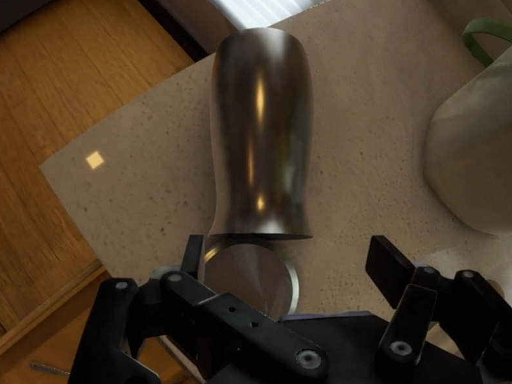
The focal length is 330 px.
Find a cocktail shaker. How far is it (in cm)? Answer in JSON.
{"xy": [260, 119], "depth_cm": 21.4}
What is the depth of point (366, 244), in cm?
30.1
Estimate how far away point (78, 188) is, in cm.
25.7
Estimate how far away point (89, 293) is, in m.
0.517
